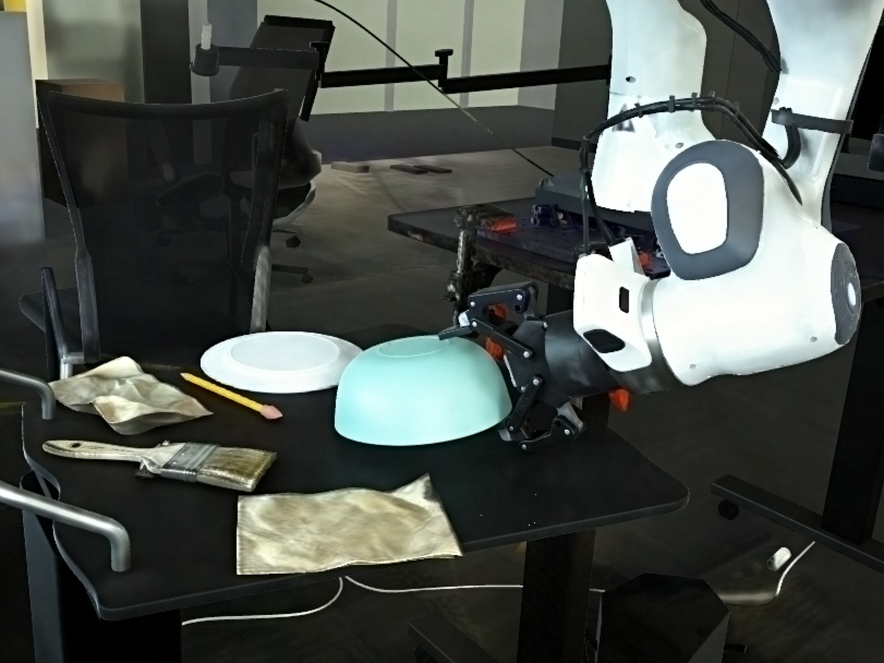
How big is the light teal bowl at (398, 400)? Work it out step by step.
Physical span ≈ 15.9 cm
Edges: (335, 401), (503, 380)
Span in pixels = √((503 - 335)² + (401 - 380)²) = 169 px
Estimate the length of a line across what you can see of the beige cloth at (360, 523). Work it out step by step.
Physical span ≈ 16.7 cm
Edges: (236, 536), (446, 515)
Span in pixels = √((446 - 236)² + (536 - 515)²) = 211 px
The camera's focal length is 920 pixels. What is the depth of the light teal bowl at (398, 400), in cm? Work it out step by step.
Depth = focal length · physical span / span in pixels = 920 · 15.9 / 169 = 86.6 cm
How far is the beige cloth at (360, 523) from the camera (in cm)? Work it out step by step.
Depth = focal length · physical span / span in pixels = 920 · 16.7 / 211 = 72.8 cm
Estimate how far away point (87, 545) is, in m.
0.694
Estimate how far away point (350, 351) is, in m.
1.089
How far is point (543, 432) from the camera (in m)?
0.841
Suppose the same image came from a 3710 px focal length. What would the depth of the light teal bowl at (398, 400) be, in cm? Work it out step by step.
Depth = focal length · physical span / span in pixels = 3710 · 15.9 / 169 = 349.0 cm
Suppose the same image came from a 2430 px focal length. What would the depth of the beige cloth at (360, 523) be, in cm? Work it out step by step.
Depth = focal length · physical span / span in pixels = 2430 · 16.7 / 211 = 192.3 cm
